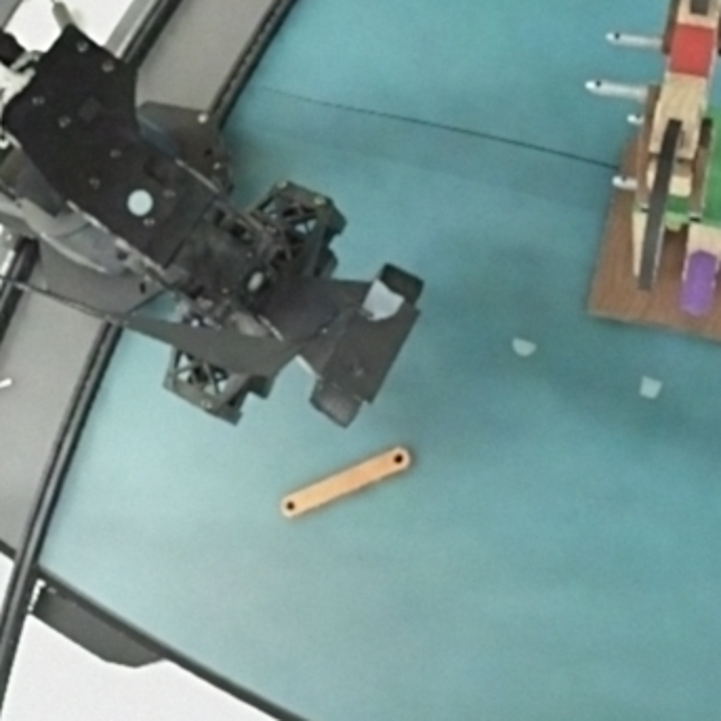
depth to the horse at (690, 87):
33 cm
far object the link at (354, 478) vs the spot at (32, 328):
the spot at (32, 328)
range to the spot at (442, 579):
53 cm
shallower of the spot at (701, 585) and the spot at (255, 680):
the spot at (701, 585)
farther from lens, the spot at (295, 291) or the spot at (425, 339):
the spot at (425, 339)
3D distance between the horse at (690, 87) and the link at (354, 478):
35 cm
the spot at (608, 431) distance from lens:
52 cm
